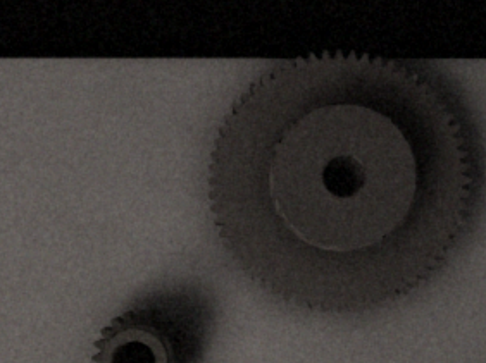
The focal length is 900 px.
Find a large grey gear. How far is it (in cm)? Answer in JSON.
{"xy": [393, 169], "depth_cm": 20.4}
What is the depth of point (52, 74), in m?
0.23
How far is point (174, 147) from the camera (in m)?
0.23
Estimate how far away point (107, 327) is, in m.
0.22
